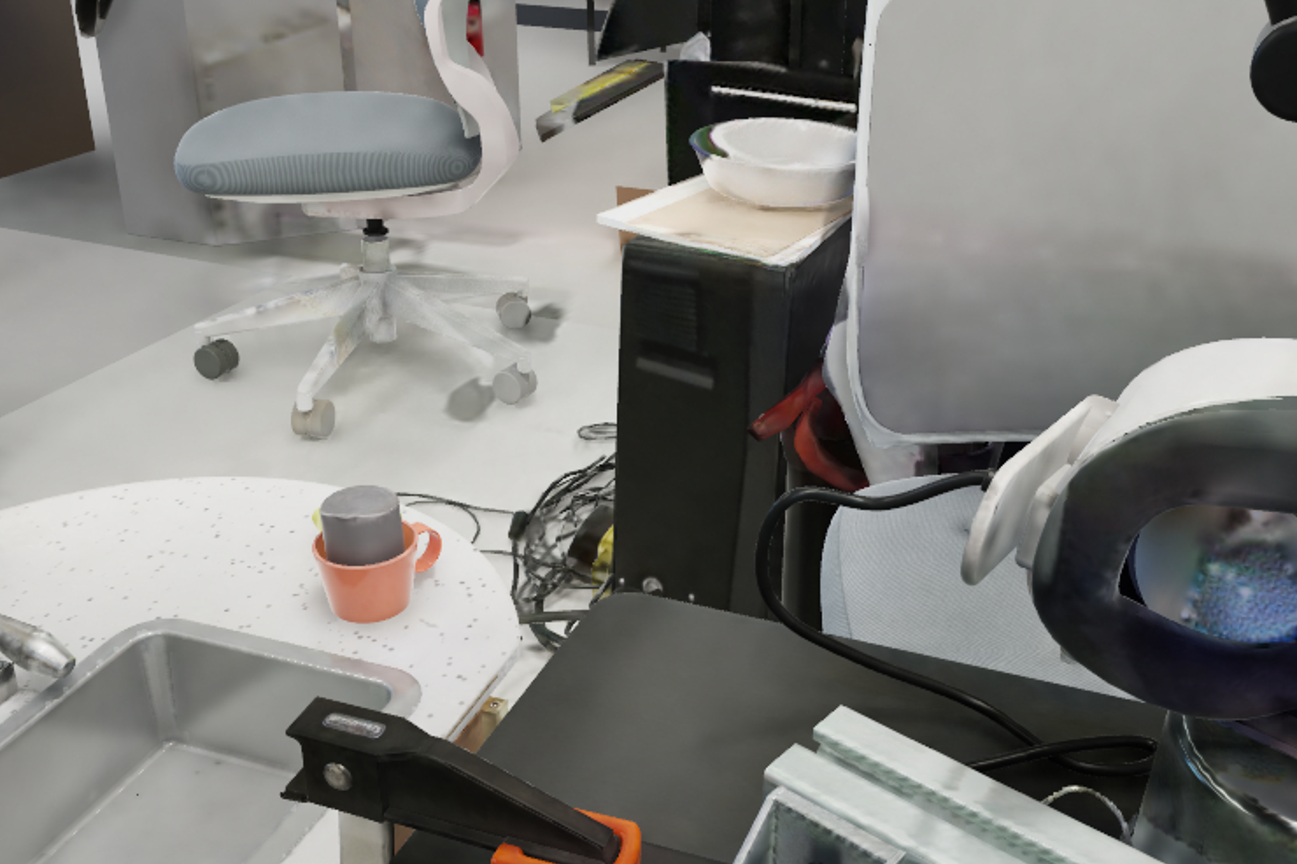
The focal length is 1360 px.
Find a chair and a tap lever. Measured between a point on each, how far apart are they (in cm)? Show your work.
Chair: pixel (242, 146), depth ≈ 218.1 cm
Tap lever: pixel (4, 630), depth ≈ 68.6 cm
Offset across the image ≈ 61.8 cm
Depth offset = 218.1 − 68.6 = 149.5 cm
Straight-line distance = √(offset across the image² + depth offset²) = √(61.8² + 149.5²) = 161.8 cm
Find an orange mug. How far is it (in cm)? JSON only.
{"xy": [365, 584], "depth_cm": 74.5}
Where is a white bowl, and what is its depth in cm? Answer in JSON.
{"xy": [758, 156], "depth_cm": 169.6}
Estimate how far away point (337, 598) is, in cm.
75.5
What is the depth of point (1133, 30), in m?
1.121
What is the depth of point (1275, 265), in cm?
110.9
